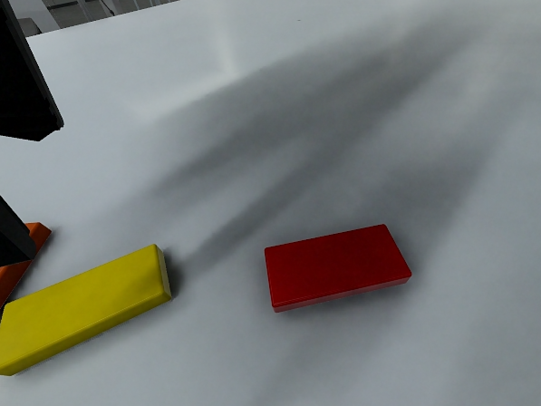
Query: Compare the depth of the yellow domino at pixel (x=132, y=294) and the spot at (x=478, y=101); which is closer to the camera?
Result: yellow domino at pixel (x=132, y=294)
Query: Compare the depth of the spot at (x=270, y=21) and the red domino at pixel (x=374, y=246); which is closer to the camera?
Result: red domino at pixel (x=374, y=246)
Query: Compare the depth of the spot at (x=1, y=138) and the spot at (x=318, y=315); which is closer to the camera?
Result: spot at (x=318, y=315)
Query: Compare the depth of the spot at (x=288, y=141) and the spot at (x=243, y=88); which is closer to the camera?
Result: spot at (x=288, y=141)
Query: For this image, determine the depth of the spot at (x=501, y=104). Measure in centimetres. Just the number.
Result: 13.1
